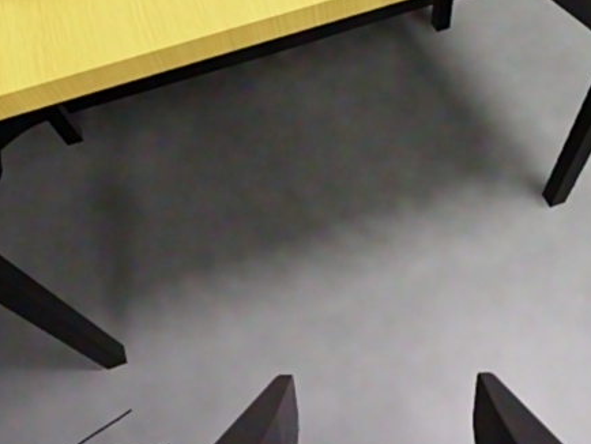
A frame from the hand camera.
Input: What's the camera's distance to pixel column 119, row 97 (m)? A rough figure will do. Just the number.
Output: 1.6
Input: If you measured straight from pixel column 335, row 79 to pixel column 19, row 116 with a ruler, what would you get (m)? A rough figure will do. Just the number.
Output: 0.8
Input: the depth at pixel column 504, row 115 (m)? A rough figure will do. Just the number.
Output: 1.4
Input: Using depth, how far is pixel column 428, row 26 from pixel column 504, row 115 (m)? A rough figure will do. Just the number.
Output: 0.4
Input: How far is pixel column 19, row 116 from where the picture was taken (m)? A rough figure will do. Just the number.
Output: 1.5
